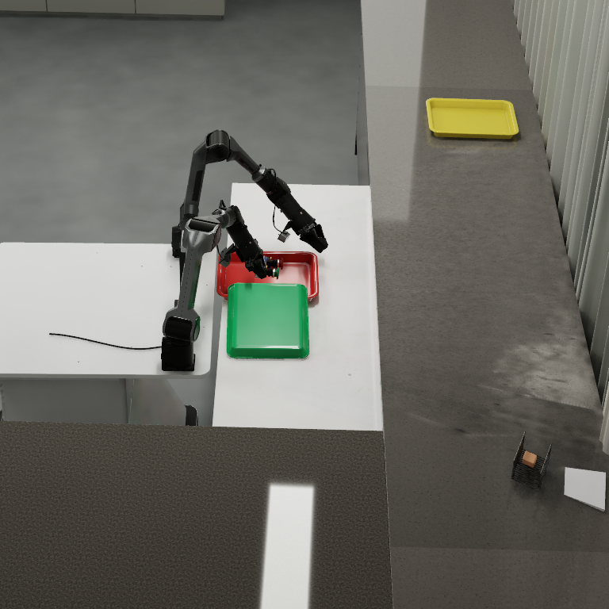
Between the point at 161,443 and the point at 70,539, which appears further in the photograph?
the point at 161,443

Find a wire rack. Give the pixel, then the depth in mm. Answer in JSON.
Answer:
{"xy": [518, 456], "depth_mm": 3871}

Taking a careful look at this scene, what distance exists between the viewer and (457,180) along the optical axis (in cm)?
506.6

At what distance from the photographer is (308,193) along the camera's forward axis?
16.933 feet

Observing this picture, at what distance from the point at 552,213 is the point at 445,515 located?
4.900 feet

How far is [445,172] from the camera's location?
510.6 cm

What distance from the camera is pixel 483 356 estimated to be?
14.058 feet

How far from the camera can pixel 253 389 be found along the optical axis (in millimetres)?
4287

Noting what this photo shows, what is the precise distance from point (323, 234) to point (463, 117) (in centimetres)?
94.3

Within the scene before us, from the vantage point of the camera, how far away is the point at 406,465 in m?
3.902

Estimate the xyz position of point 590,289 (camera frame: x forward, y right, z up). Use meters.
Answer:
(4.428, 0.844, 0.046)

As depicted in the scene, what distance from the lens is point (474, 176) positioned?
200.42 inches

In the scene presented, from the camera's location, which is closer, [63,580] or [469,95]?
[63,580]

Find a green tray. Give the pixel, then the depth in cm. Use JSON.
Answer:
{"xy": [252, 322], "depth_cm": 447.9}

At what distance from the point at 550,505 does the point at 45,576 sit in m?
1.268

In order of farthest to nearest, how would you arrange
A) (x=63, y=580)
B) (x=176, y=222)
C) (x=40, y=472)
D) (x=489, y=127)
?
1. (x=176, y=222)
2. (x=489, y=127)
3. (x=40, y=472)
4. (x=63, y=580)

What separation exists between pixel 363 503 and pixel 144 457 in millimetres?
586

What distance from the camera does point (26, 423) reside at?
3995 mm

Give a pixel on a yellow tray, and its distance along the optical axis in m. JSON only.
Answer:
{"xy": [464, 116], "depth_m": 5.422}

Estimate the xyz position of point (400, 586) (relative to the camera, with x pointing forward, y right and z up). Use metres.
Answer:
(3.558, 0.229, -0.669)
